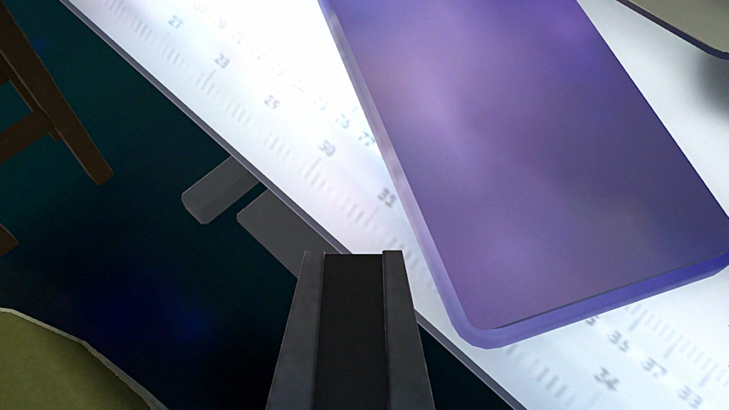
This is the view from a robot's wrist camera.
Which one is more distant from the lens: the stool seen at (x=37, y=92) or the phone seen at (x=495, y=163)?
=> The stool
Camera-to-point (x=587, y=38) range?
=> 19.0 cm
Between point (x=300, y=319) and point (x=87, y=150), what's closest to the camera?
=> Point (x=300, y=319)
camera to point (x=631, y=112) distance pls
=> 17.7 cm
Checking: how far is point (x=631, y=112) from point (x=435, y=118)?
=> 5.5 cm
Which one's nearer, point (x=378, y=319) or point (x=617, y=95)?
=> Point (x=378, y=319)
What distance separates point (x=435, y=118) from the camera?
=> 17.6 cm
